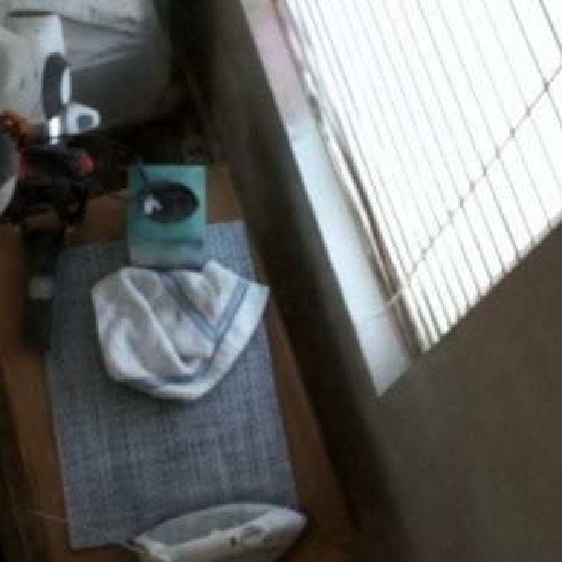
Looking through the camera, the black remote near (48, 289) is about 5.2 feet away.
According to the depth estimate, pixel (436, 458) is 4.2 feet from the camera.
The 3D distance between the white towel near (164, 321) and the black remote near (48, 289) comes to 0.6 feet.
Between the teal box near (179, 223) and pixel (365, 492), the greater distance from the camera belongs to pixel (365, 492).
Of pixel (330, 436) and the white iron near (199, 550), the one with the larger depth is pixel (330, 436).
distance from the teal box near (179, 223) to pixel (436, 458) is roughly 1.6 feet
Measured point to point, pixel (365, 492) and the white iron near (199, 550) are 1.5 feet apart.
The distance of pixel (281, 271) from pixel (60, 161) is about 2.1 feet.
